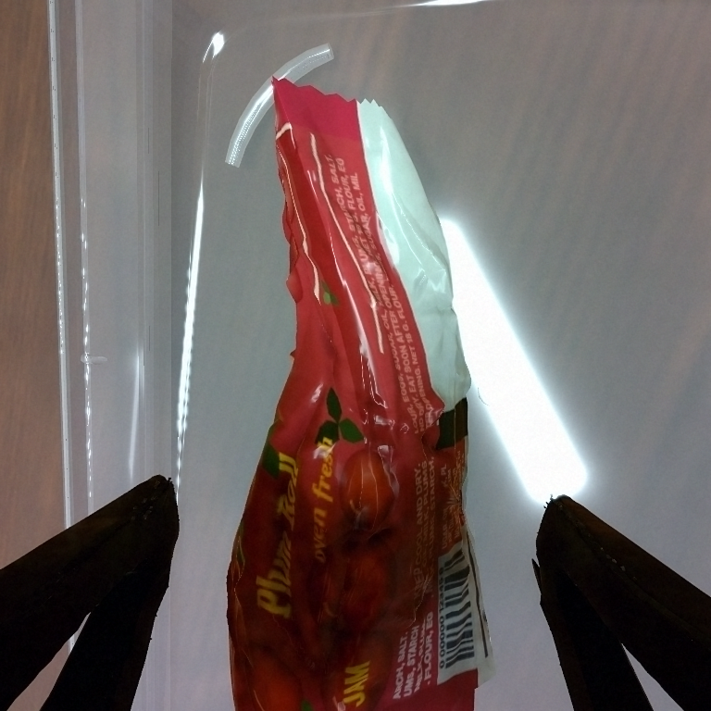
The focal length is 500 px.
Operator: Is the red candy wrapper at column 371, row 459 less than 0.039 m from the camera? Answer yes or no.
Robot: No
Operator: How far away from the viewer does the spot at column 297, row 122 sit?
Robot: It's 0.090 m away.
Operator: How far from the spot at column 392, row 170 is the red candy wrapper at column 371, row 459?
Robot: The distance is about 0.054 m.
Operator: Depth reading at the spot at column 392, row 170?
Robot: It's 0.094 m away.
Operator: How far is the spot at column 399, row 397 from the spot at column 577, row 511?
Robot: That's roughly 0.036 m.
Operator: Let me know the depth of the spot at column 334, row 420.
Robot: Depth: 0.093 m.
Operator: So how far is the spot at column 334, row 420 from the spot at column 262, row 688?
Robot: Roughly 0.053 m in a straight line.
